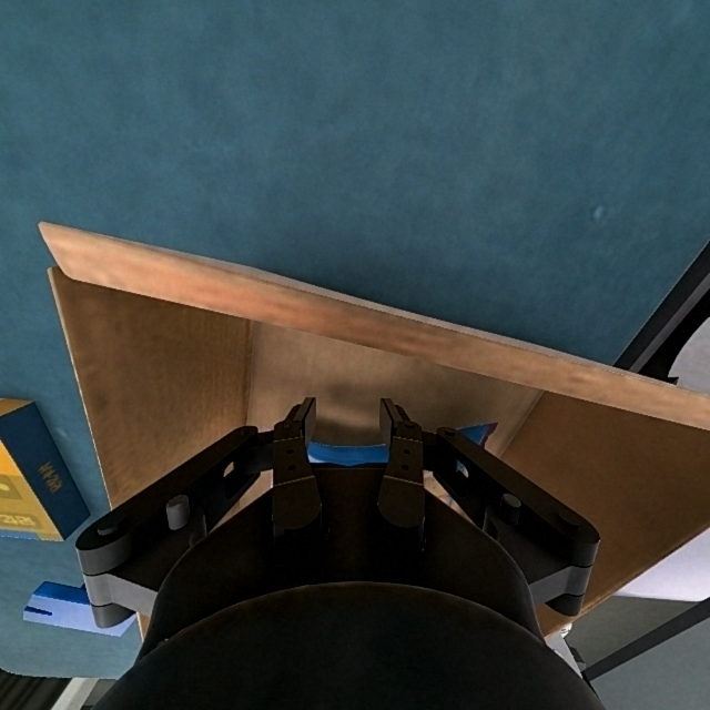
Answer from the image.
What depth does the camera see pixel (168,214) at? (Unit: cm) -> 13.1 centimeters
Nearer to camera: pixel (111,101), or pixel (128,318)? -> pixel (128,318)
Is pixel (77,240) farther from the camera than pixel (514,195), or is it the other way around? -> pixel (514,195)
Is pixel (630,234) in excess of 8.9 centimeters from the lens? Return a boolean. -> true
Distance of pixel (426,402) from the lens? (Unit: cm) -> 18.6 centimeters
